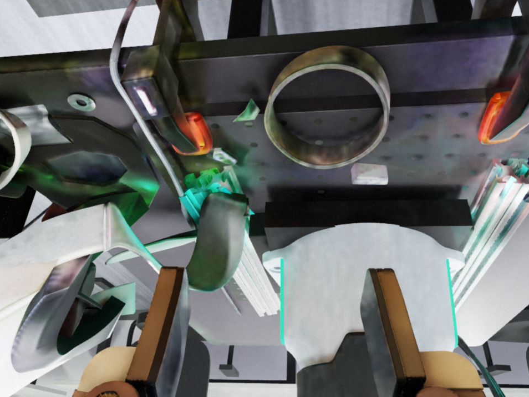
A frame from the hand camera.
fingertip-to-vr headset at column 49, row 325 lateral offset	16.4cm to the left.
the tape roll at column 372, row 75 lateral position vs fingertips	5.9cm to the right.
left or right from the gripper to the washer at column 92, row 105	Left.
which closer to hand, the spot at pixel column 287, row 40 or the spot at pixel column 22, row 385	The spot at pixel column 287, row 40.
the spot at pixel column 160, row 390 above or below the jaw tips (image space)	Below.
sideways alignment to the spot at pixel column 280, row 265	0.5cm to the right.
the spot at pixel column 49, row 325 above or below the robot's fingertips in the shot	Below.
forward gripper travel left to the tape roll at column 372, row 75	16.5cm.
